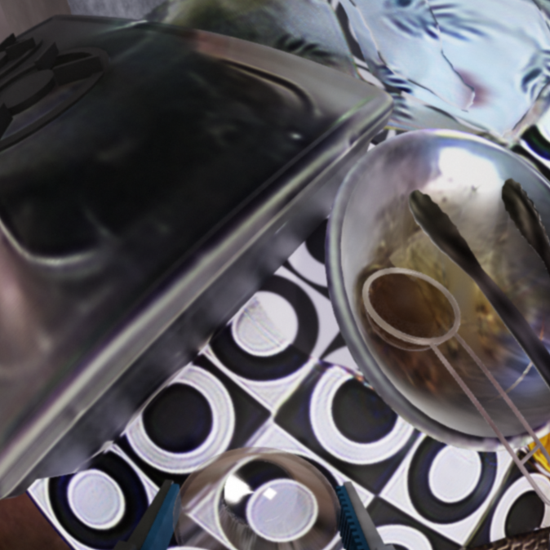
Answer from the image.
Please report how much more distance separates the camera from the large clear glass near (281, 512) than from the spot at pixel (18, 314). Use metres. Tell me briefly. 0.031 meters.
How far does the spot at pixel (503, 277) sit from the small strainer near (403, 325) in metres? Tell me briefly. 0.123 meters or so.
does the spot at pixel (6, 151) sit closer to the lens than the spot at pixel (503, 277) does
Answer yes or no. yes
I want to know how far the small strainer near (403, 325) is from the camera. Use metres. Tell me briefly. 0.250 meters or so.
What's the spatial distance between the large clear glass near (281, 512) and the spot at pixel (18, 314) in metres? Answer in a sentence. The distance is about 0.195 meters.
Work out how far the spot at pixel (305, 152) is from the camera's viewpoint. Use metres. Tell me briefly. Somewhere near 0.189 meters.
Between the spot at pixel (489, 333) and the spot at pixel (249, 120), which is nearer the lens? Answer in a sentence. I'd say the spot at pixel (249, 120).
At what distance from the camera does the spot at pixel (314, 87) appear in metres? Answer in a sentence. The camera is 0.233 meters from the spot at pixel (314, 87).
